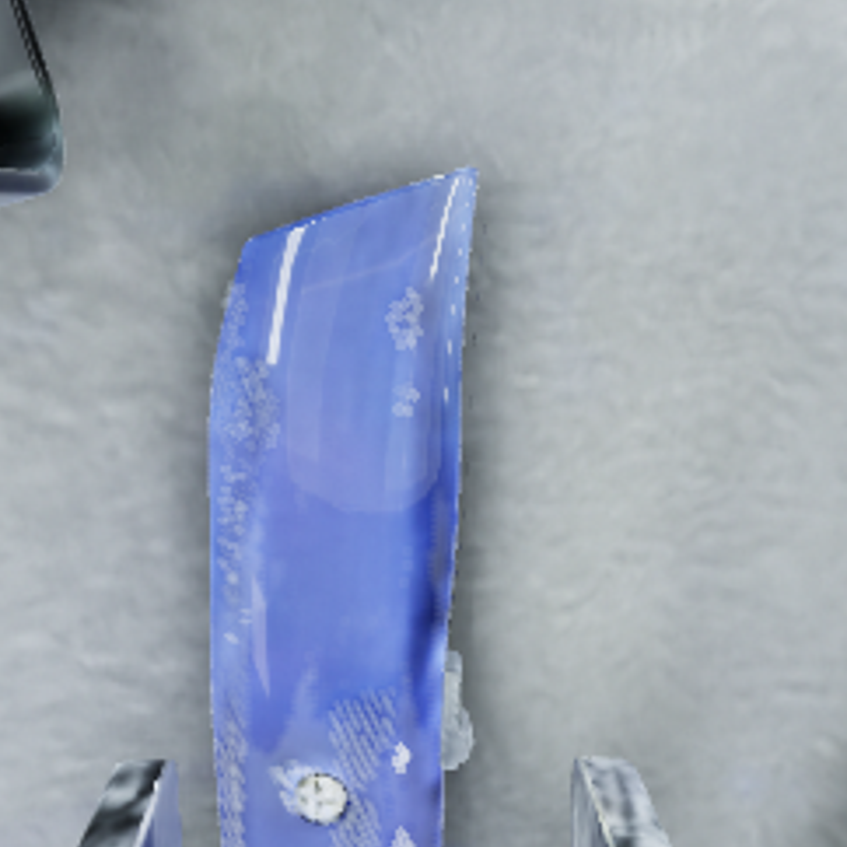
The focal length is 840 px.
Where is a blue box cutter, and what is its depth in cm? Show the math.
Location: (362, 547)
Edge pixels: (210, 581), (450, 583)
Size in the image = sqrt((450 - 210)^2 + (583 - 581)^2) = 240 px
Real size: about 3.2 cm
Distance from the camera = focal length * real size / size in the image = 840 * 3.2 / 240 = 11.2 cm
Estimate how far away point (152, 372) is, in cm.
11.5
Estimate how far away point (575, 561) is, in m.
0.12
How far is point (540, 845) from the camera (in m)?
0.13
